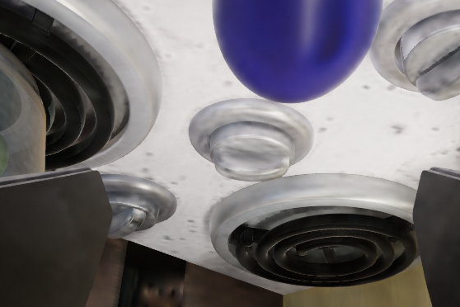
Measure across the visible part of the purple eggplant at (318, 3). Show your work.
Real size ≈ 3.7 cm
Opposite edges: (211, 3), (383, 3)
Apparent size = 383 - 211 = 172 px
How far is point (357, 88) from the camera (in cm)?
22.1
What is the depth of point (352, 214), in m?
0.289
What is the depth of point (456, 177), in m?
0.076
